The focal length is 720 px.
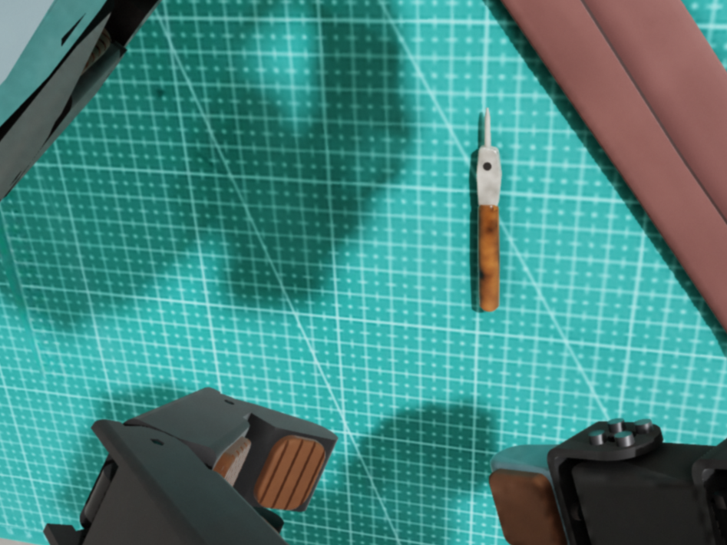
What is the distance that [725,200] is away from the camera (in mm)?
192

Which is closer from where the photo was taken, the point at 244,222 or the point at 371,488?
the point at 244,222

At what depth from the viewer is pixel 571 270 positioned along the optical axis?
0.720 ft

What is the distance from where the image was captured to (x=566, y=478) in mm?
157

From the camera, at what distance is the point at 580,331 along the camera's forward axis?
0.227m

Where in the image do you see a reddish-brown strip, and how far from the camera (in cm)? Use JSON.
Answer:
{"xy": [644, 61], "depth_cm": 18.4}

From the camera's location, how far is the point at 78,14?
0.037 meters

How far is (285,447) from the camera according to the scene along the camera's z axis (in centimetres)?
16.8

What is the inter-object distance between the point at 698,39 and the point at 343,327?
0.468 feet

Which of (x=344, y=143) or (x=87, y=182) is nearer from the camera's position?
(x=344, y=143)

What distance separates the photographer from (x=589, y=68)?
186mm

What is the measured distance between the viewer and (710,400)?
0.224 m

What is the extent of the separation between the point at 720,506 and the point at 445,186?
0.123 m

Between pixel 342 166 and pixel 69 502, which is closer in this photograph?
pixel 342 166

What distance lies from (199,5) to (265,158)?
0.049 metres

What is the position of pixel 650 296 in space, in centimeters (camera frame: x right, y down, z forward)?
(8.9, 0.7, 21.6)

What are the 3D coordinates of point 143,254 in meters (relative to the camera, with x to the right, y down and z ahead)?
(-0.078, -0.007, 0.263)
